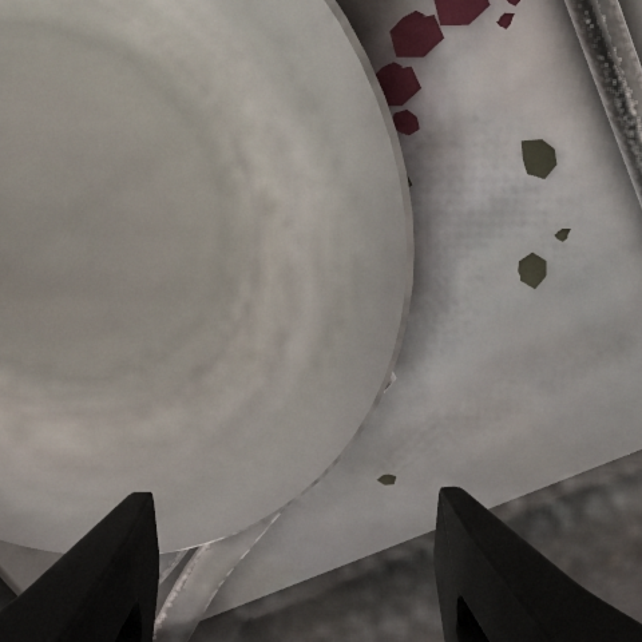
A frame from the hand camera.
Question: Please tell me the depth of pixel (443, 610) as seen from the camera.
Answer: About 11.2 cm

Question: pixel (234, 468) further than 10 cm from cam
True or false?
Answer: True

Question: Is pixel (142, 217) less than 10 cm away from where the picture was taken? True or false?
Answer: False

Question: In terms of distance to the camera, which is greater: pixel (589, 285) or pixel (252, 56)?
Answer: Pixel (589, 285)

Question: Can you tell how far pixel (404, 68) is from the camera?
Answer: About 20.8 cm

